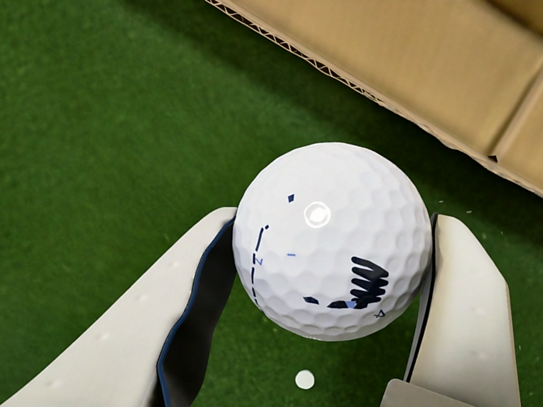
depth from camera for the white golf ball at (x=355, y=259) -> ~8.4 cm
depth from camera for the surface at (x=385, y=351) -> ~20.1 cm
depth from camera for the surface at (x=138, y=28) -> ~18.9 cm
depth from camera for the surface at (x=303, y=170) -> ~9.1 cm
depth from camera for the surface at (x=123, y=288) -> ~20.3 cm
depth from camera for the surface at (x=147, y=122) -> ~19.3 cm
